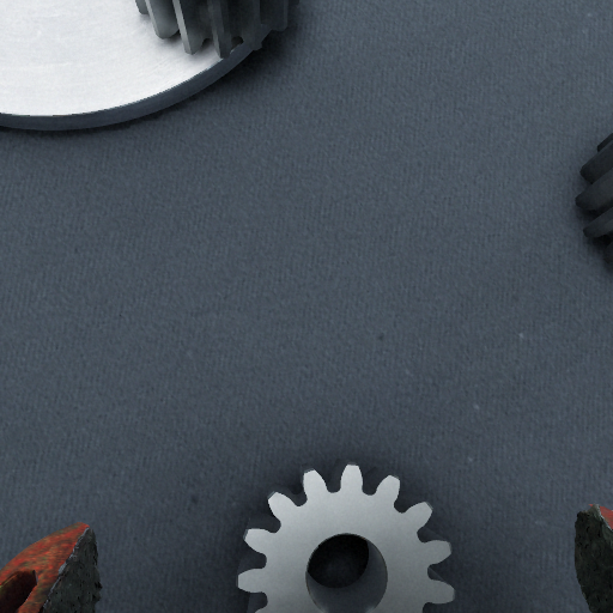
1. Who's farther from the camera here, point (125, 18) or the planetary gear at (377, 519)?
Point (125, 18).
2. Distance from the planetary gear at (377, 519) to point (242, 490)? Report lengths in cm.
3.8 centimeters.
3. Please tell me the depth of point (371, 53) as seen from the camera. Report lengths in cm.
17.7 centimeters.
4. the depth at point (560, 259)? Report lengths in cm.
16.8 centimeters.
5. Report the depth value at point (99, 131). Report lengths in cm.
16.9 centimeters.
6. Range to point (242, 490)? Report lengths in cm.
15.4 centimeters.
7. distance camera point (16, 339)
Report lengths in cm.
15.9 centimeters.
8. In this picture, how far from the camera is point (504, 541)? Report lengths in cm.
15.4 centimeters.
